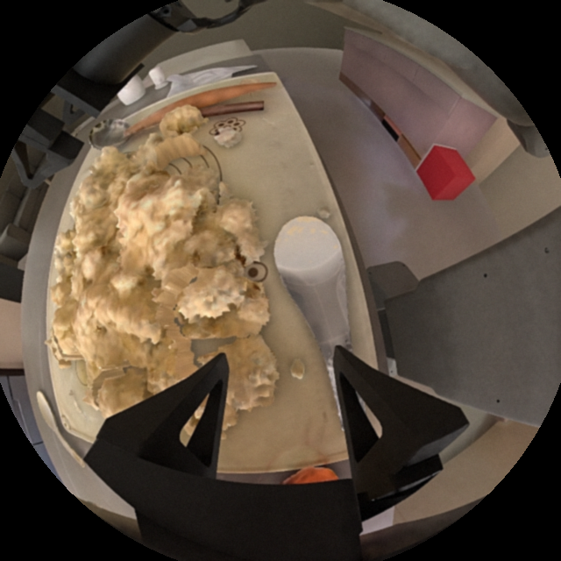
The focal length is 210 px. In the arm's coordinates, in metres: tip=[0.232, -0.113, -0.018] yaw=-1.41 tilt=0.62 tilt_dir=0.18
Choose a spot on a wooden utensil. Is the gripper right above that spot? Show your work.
Wooden utensil: at (214, 97)
Spot straight below the gripper: (282, 346)
Gap right in the picture ≈ -0.110 m
Gap up in the picture ≈ 0.400 m
Picture right, in the arm's axes = (cos(yaw), sin(yaw)) = (cos(-1.41), sin(-1.41)) = (0.160, -0.987)
Picture up, in the arm's axes = (-sin(yaw), cos(yaw)) = (0.987, 0.160)
Move = gap right × picture right + gap up × picture up = -0.110 × (0.160, -0.987) + 0.400 × (0.987, 0.160) = (0.377, 0.173) m
Target = tip + move = (0.232, -0.113) + (0.377, 0.173) = (0.609, 0.060) m
Length of the move = √(0.377² + 0.173²) = 0.415 m
Lined up (within 0.02 m)? 0.415 ≥ 0.02, so no
